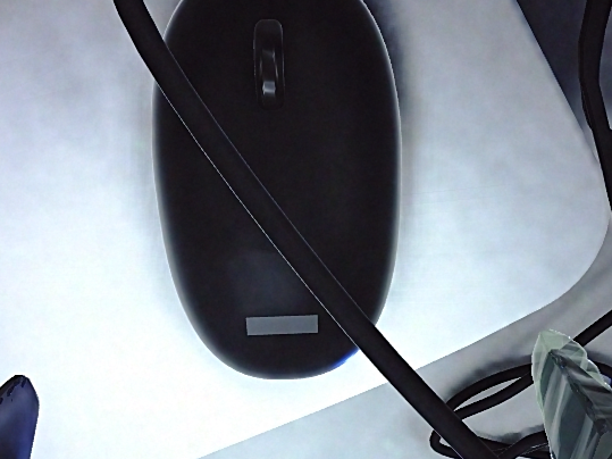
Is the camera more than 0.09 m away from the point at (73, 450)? yes
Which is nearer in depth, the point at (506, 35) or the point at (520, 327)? point at (506, 35)
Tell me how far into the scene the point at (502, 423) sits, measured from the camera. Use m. 0.274
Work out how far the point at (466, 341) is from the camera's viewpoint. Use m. 0.195
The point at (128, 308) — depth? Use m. 0.188
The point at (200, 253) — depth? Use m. 0.144
